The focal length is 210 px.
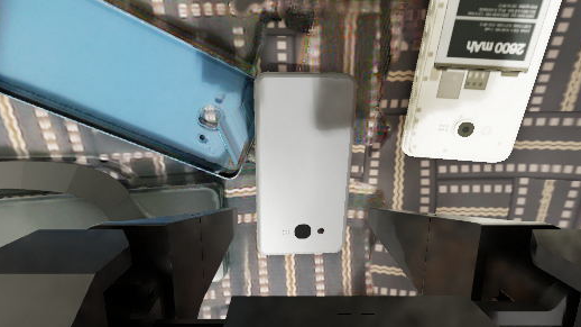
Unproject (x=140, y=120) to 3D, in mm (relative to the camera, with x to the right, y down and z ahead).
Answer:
(-108, -31, 144)

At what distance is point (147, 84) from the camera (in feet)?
0.447

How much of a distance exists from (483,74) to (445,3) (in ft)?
0.169

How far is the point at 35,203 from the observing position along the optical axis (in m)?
0.145

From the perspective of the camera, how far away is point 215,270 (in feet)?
0.350

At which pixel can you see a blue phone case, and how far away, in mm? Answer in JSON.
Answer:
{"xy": [92, 56], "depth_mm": 126}

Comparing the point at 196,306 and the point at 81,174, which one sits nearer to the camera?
the point at 196,306

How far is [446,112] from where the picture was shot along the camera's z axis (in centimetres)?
14.7

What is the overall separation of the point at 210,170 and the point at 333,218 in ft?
0.347

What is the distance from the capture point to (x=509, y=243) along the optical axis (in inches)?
2.94

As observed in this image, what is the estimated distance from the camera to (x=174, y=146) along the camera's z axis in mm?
154

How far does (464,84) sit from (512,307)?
0.134 meters

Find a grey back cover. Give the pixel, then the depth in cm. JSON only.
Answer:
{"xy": [298, 159], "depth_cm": 15.9}

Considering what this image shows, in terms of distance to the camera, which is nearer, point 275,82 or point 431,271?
point 431,271

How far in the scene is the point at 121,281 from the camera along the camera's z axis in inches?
2.55

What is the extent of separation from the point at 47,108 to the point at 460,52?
272 millimetres

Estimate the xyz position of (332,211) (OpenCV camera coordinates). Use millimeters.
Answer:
(32, 37, 175)

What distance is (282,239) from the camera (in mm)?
177

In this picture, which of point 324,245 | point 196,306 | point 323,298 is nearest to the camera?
point 323,298
